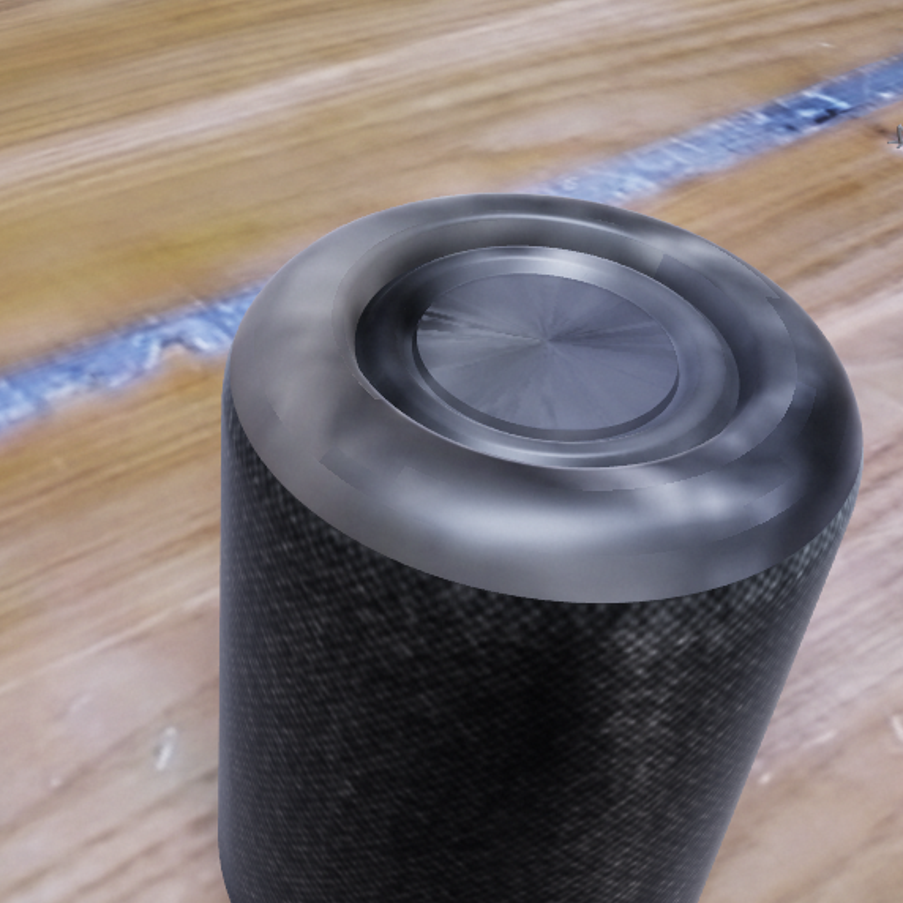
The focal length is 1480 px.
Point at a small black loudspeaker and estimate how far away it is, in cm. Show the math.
Location: (428, 712)
Edges: (219, 577), (825, 581)
Size in the image = √((825 - 219)² + (581 - 577)²) = 606 px
Real size ≈ 7.1 cm
Depth = focal length · real size / size in the image = 1480 · 7.1 / 606 = 17.3 cm
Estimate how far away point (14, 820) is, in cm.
24.6
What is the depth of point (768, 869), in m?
0.244
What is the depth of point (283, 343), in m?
0.174
